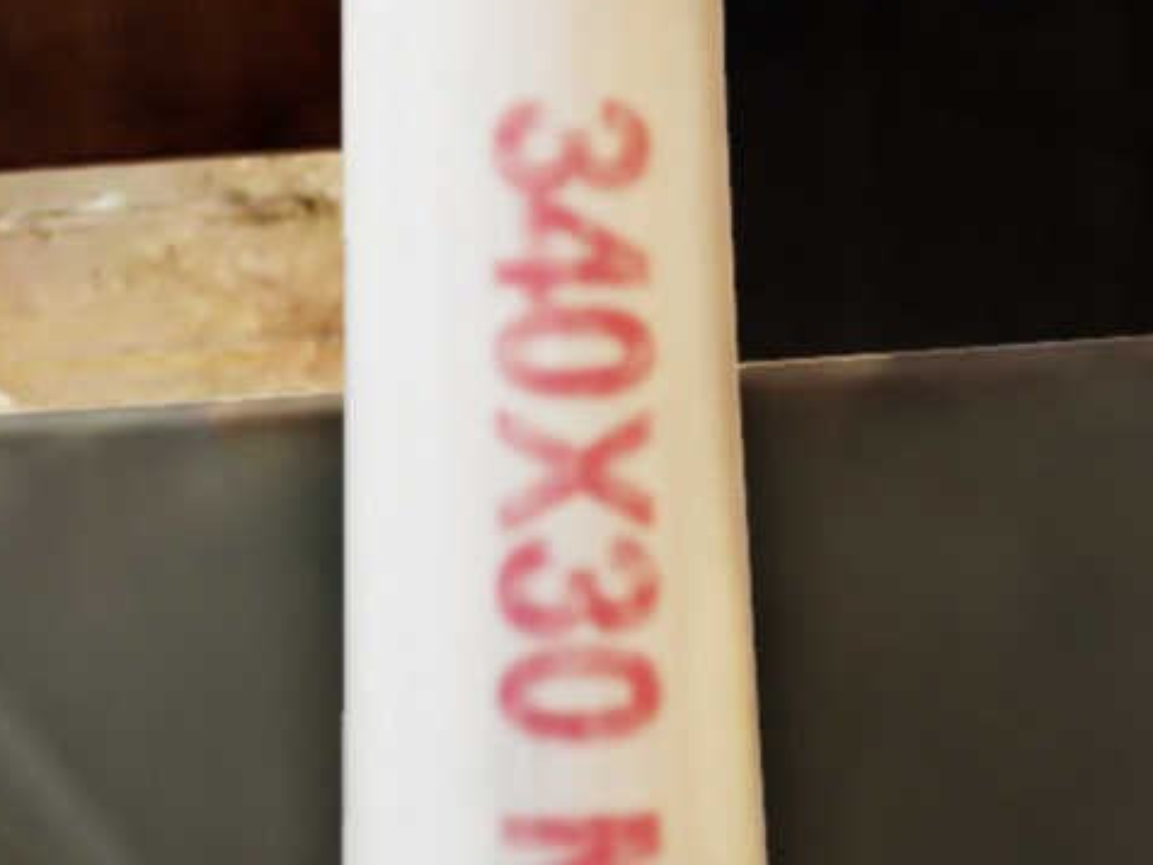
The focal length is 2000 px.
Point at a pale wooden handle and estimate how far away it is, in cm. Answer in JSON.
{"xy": [521, 517], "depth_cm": 15.0}
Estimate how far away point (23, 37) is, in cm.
41.3
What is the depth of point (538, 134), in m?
0.154
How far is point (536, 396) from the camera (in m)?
0.152
